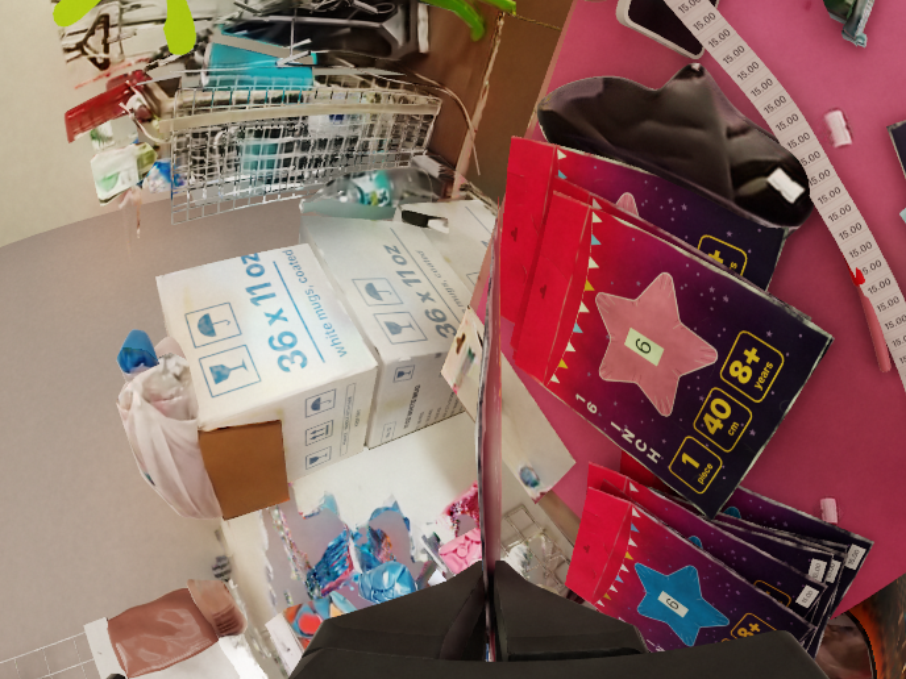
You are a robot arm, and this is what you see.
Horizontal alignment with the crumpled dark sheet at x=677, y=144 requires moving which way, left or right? Right
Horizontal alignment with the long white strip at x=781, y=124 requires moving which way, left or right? Right
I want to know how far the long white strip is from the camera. 20.8 centimeters
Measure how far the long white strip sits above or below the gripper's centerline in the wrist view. 19.4 centimeters up
